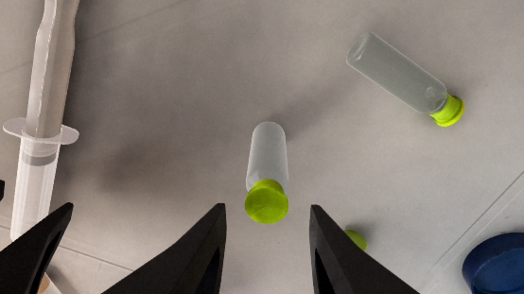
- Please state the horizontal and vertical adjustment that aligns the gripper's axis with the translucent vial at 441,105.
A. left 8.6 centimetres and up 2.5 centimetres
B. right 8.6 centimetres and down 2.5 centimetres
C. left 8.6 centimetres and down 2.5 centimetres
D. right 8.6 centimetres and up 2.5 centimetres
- D
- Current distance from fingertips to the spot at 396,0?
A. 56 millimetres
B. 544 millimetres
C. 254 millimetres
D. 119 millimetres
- D
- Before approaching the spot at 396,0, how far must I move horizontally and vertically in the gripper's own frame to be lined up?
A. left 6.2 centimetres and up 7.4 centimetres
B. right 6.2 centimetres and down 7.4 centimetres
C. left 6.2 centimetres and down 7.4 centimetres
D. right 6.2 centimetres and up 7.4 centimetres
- D
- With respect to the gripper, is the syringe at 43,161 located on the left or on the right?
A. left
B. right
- A
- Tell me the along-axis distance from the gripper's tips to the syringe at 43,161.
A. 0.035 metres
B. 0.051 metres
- B
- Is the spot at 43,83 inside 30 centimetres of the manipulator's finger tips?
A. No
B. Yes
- B
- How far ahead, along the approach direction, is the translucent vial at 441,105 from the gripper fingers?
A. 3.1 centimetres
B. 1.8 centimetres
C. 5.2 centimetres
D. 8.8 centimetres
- C
